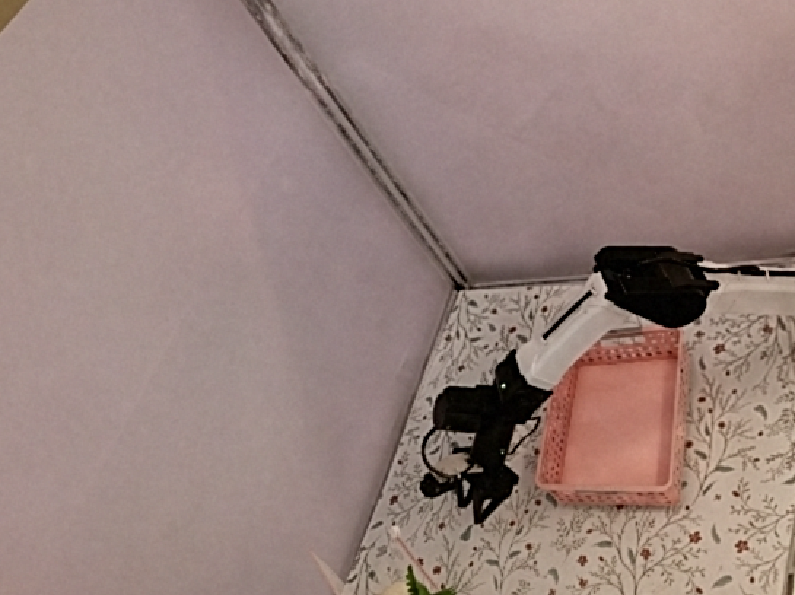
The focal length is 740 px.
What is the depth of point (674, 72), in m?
1.073
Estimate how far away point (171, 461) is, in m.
1.080
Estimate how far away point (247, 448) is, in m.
1.197
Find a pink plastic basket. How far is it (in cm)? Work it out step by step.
Pixel: (611, 452)
Edge pixels: (607, 504), (618, 328)
Size in the image = √((618 - 607)² + (504 - 328)²) = 176 px
Real size ≈ 29.6 cm
Distance from the camera = focal length × real size / size in the image = 740 × 29.6 / 176 = 124.5 cm
